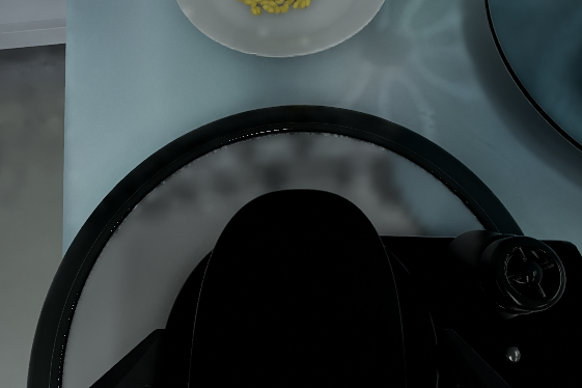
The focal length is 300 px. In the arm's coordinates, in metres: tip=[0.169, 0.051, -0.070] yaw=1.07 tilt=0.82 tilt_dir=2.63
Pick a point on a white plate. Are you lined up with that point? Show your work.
White plate: at (204, 14)
Spot straight below the gripper: (305, 334)
Error right in the image ≈ -0.070 m
Error up in the image ≈ 0.190 m
Image right, in the arm's axes = (cos(yaw), sin(yaw)) = (cos(1.07), sin(1.07)) = (0.480, 0.877)
Image up, in the arm's axes = (-sin(yaw), cos(yaw)) = (-0.877, 0.480)
Move = error right × image right + error up × image up = -0.070 × (0.480, 0.877) + 0.190 × (-0.877, 0.480) = (-0.200, 0.030) m
Target = tip + move = (0.169, 0.051) + (-0.200, 0.030) = (-0.031, 0.081) m
Distance to move = √((-0.200)² + 0.030²) = 0.202 m
Lined up (within 0.02 m)? 0.202 ≥ 0.02, so no
